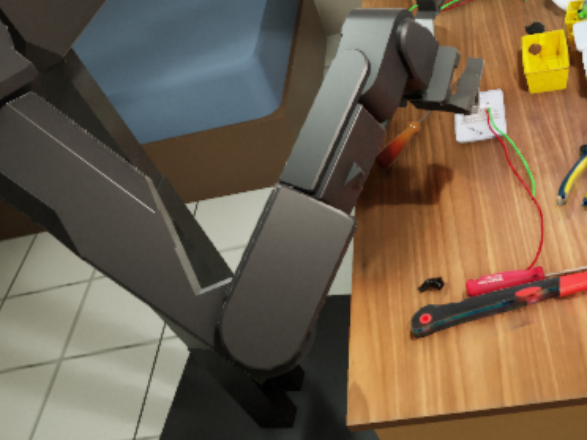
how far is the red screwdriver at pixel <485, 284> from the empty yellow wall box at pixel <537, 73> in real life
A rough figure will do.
approx. 42cm
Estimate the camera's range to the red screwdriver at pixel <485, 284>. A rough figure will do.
approx. 74cm
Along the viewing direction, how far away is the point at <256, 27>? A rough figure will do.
approx. 223cm
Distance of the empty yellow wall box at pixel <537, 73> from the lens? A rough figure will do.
approx. 96cm
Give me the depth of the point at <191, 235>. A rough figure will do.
approx. 109cm
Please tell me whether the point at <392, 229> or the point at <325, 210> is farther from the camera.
the point at <392, 229>
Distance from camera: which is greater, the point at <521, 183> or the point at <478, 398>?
the point at <521, 183>
